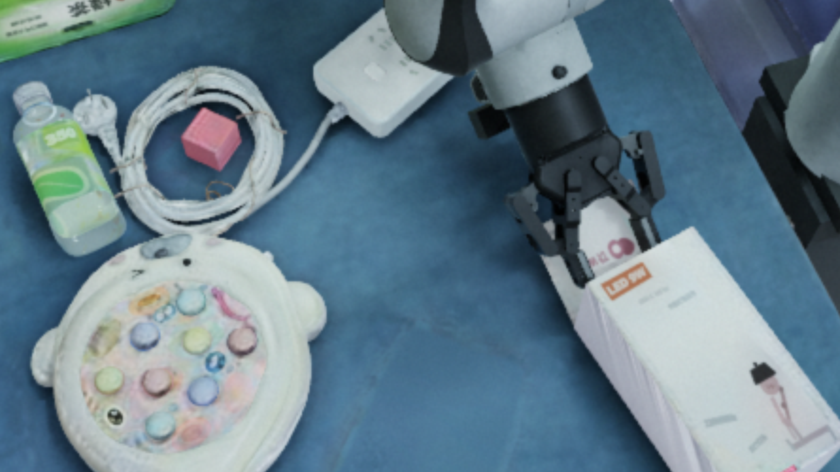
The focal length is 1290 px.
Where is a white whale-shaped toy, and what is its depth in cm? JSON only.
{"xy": [184, 416], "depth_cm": 99.8}
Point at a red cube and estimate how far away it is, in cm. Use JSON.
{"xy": [206, 131], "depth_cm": 114.4}
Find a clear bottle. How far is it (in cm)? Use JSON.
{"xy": [82, 212], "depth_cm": 107.0}
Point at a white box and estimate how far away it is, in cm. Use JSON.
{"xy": [776, 437], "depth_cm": 95.8}
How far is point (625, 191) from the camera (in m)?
1.065
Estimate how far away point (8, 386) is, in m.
1.052
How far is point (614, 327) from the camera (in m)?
1.002
